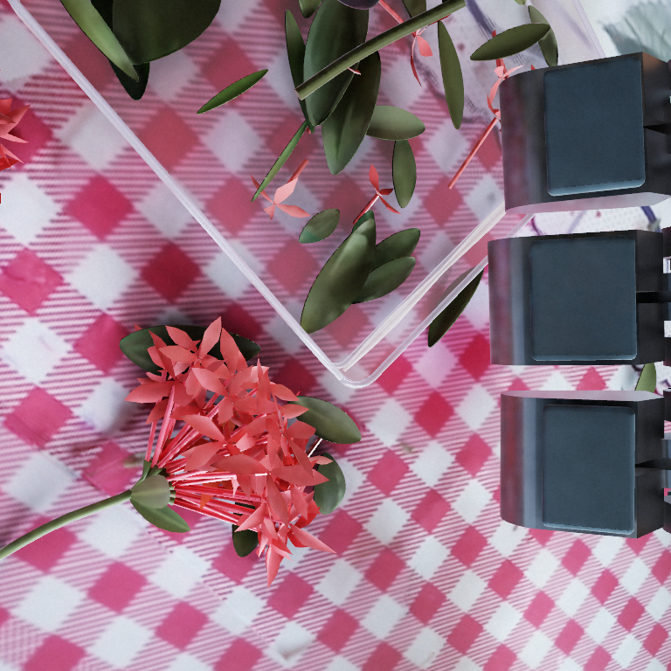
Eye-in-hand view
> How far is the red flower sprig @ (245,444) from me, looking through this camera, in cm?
I'd say 14 cm.
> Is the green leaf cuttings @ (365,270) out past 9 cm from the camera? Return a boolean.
True
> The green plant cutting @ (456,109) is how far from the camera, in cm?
Roughly 12 cm.
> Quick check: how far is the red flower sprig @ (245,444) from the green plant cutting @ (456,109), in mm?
I'd say 79 mm.
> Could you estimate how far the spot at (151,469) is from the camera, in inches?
Close to 6 in.
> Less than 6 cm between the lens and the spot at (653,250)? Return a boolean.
False
